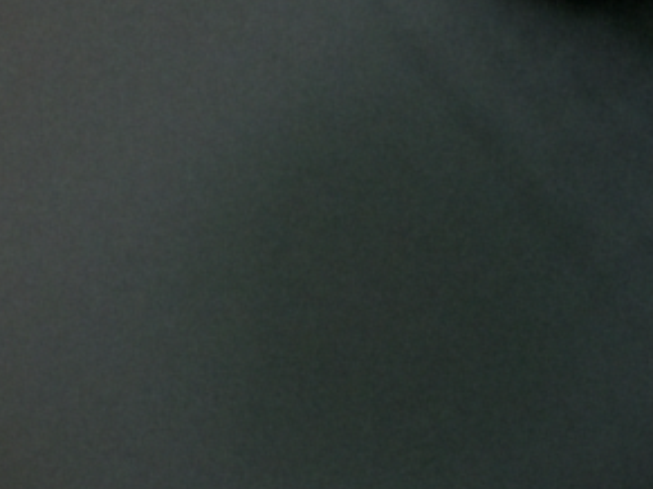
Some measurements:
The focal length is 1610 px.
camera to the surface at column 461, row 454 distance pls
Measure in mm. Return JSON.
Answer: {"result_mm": 247}
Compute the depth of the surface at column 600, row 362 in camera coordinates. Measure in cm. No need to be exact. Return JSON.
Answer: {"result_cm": 24}
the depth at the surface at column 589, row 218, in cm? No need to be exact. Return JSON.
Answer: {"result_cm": 24}
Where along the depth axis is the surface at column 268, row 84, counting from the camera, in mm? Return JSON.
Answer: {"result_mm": 262}
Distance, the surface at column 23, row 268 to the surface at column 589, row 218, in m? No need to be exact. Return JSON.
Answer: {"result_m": 0.10}
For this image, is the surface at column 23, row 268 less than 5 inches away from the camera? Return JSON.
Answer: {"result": false}
